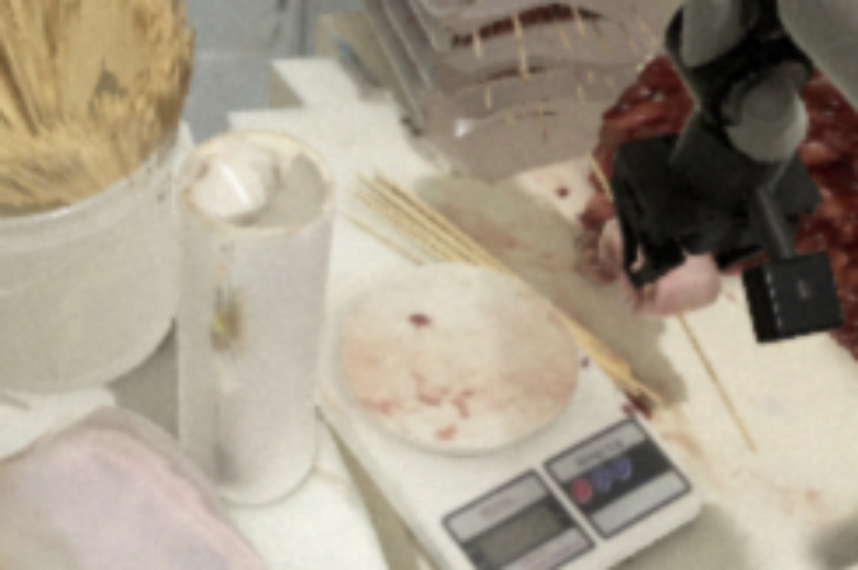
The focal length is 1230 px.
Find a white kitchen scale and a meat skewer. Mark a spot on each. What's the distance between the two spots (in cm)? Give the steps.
White kitchen scale: pixel (474, 421), depth ≈ 71.4 cm
Meat skewer: pixel (677, 302), depth ≈ 74.8 cm
Difference across the image ≈ 14.6 cm
Depth difference = 74.8 − 71.4 = 3.4 cm
Total distance = √(difference across the image² + depth difference²) = √(14.6² + 3.4²) = 15.0 cm
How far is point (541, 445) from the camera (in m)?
0.725
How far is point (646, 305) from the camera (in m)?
0.746
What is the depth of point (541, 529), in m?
0.692
